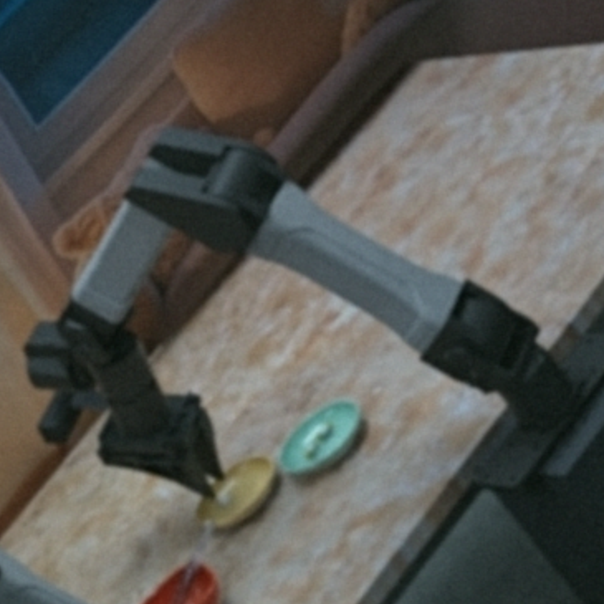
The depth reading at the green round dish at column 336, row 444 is three hundred fifty-six centimetres.
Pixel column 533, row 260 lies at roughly three hundred sixty centimetres from the camera.
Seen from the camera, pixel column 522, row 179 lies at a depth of three hundred seventy-six centimetres.
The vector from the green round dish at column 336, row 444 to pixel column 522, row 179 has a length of forty centimetres.
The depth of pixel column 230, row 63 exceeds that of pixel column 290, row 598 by sixty centimetres.
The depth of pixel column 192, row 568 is three hundred forty-six centimetres.
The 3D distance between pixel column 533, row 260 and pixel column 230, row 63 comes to fifty-five centimetres.
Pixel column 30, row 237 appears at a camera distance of three hundred eighty-seven centimetres.
